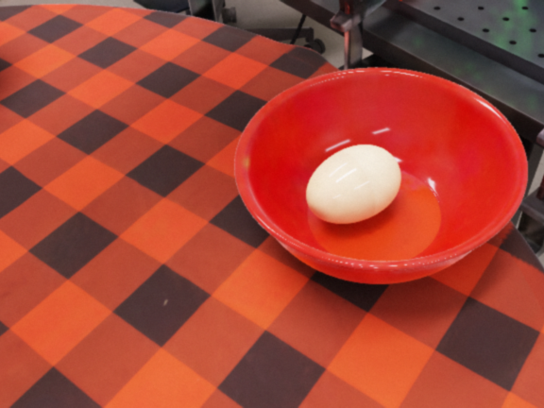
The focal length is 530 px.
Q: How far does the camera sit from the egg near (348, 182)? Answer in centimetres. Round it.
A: 30 centimeters.
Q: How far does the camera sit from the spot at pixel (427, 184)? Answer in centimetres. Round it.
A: 35 centimeters.
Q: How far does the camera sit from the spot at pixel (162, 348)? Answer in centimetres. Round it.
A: 29 centimeters.
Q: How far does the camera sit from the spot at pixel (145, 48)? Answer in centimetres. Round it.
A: 50 centimeters.
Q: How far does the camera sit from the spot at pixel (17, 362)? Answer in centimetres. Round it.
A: 30 centimeters.
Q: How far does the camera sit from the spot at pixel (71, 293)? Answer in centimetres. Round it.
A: 32 centimeters.
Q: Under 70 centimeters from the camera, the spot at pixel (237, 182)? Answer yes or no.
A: Yes.
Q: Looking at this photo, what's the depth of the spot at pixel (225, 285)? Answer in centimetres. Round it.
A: 31 centimeters.
